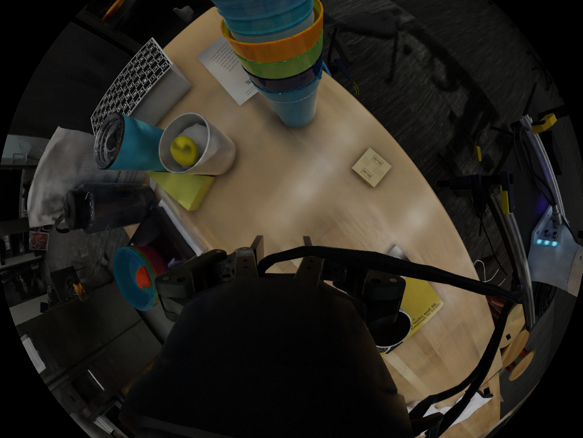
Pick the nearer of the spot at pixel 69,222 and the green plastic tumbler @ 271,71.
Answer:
Going with the green plastic tumbler @ 271,71.
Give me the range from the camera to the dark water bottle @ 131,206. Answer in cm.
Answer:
Roughly 31 cm.
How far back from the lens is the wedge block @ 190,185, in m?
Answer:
0.34 m.
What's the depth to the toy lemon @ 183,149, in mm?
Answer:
Roughly 233 mm from the viewpoint.
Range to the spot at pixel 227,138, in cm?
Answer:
The spot at pixel 227,138 sits about 31 cm away.
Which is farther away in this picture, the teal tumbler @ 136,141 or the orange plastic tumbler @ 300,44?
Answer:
The more distant is the teal tumbler.
